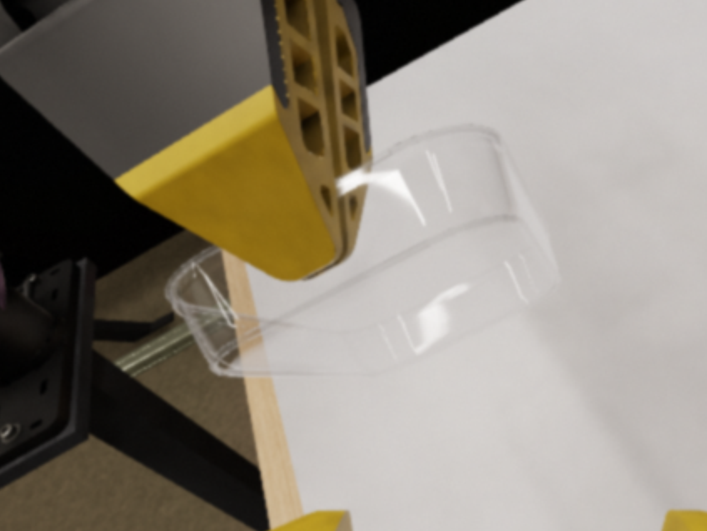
Q: Let me know the depth of the clear plastic container at 432,229. I need it in inches. Just the number.
A: 5.2
Q: Find the distance between the point at 25,9 and the camera. I need it in inches. Just the number.
A: 5.7
Q: Hey, which is nearer the camera, the point at 532,2 or the point at 218,426?
A: point at 532,2
Q: camera to the point at 587,237 distance pls
I need it in inches. Just the number.
A: 15.1
Q: How far off is the point at 34,413 from the clear plastic container at 432,229 (inches)? Just the number.
A: 17.0
Q: How far does the camera sit from the point at 415,35 (inches)? Just the number.
A: 55.8
Q: Now find how far the point at 415,35 is from the point at 25,9. I need it in inches. Just the number.
A: 53.8
Q: How much further from the camera does the point at 12,266 appear to be than the point at 34,413 (inches)? Just the number.
A: 42.5
